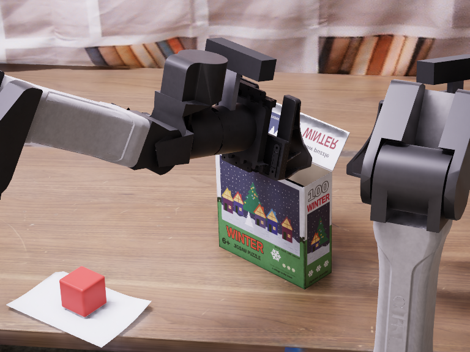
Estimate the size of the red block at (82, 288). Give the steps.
Physical span ≈ 6.6 cm
Opposite edges: (80, 266), (85, 316)
Span in pixels = √((85 - 80)² + (316 - 266)²) = 50 px
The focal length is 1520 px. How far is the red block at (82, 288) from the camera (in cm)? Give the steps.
Depth = focal length × physical span / span in pixels = 1520 × 6.6 / 50 = 200.6 cm
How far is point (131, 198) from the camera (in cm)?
212.3
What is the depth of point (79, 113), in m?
1.560
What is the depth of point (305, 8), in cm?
239.8
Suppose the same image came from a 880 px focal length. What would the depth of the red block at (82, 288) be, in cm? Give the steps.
Depth = focal length × physical span / span in pixels = 880 × 6.6 / 50 = 116.2 cm
